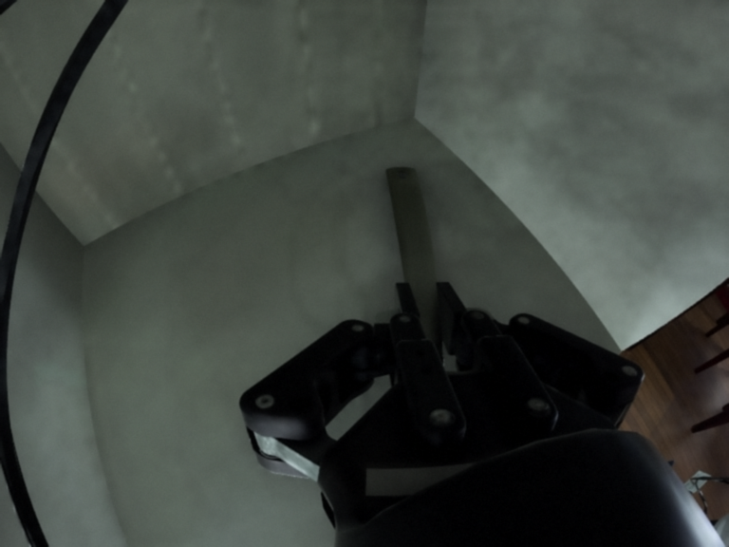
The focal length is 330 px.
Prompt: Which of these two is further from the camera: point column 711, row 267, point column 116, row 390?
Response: point column 116, row 390

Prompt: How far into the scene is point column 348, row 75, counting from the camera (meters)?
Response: 0.241

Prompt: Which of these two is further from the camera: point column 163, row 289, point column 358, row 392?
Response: point column 163, row 289

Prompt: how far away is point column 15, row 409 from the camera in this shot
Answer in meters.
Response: 0.090

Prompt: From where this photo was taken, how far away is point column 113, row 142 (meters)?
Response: 0.181

